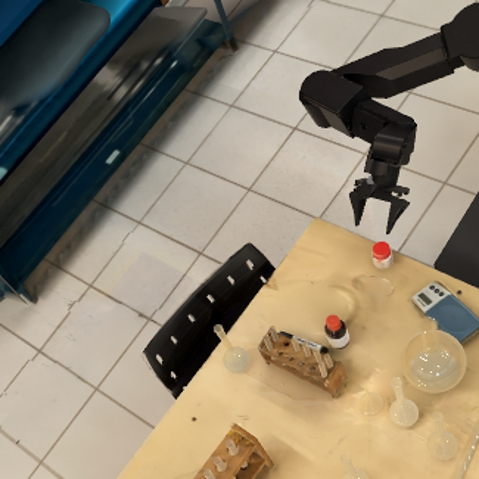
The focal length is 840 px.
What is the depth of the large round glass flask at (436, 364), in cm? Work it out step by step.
Actual span ≈ 12.5 cm
Opposite edges: (409, 339), (457, 383)
Span in the image = √((457 − 409)² + (383 − 339)²) = 65 px
Distance from the camera = focal length × actual span ÷ span in the image = 840 × 12.5 ÷ 65 = 161.5 cm
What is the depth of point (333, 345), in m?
1.852
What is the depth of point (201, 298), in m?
2.102
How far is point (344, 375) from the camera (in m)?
1.797
